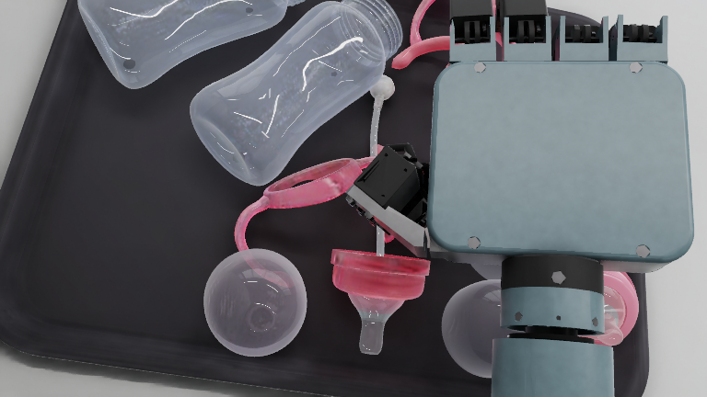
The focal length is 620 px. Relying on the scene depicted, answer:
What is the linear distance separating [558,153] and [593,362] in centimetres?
8.8

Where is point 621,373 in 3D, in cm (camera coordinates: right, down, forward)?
(17.3, 11.3, 39.9)

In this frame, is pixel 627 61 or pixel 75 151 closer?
pixel 627 61

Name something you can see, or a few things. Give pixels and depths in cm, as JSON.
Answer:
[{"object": "pink bottle handle", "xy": [442, 44], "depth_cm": 45.0}, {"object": "clear bottle", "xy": [304, 82], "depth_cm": 37.4}, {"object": "pink collar", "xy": [362, 271], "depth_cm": 35.0}, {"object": "clear dome cap", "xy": [254, 323], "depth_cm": 32.5}]

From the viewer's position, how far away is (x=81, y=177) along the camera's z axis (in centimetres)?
39.4

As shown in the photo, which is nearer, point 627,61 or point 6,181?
point 627,61

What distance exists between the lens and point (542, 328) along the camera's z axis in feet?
0.831

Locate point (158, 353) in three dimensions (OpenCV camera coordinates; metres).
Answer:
(-0.111, 0.088, 0.353)

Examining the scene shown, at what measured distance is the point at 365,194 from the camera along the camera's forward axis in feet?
0.885

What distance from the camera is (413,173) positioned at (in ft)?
0.887

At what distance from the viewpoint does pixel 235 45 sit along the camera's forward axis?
1.459 feet

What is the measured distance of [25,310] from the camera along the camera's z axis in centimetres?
36.0

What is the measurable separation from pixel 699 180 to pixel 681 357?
5.46 inches

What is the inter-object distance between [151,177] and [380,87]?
0.166 meters

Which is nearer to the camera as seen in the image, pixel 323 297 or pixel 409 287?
pixel 409 287

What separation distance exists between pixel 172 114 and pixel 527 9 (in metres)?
0.241

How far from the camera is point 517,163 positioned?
0.268m

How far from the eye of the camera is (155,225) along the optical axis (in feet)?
1.284
